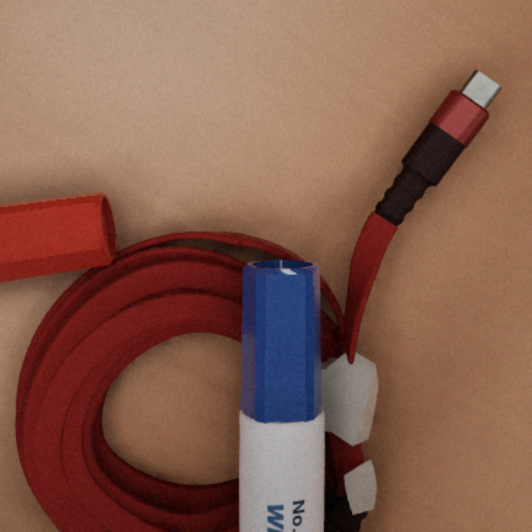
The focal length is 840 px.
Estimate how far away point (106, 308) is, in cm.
18.4
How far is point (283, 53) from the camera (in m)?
0.184
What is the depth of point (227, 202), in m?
0.191
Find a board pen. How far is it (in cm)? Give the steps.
Position in the image: (283, 483)
Edge pixels: (238, 469), (323, 469)
Span in pixels = 323 - 238 = 85 px
True span ~ 1.8 cm
Depth = focal length * true span / span in pixels = 840 * 1.8 / 85 = 17.8 cm
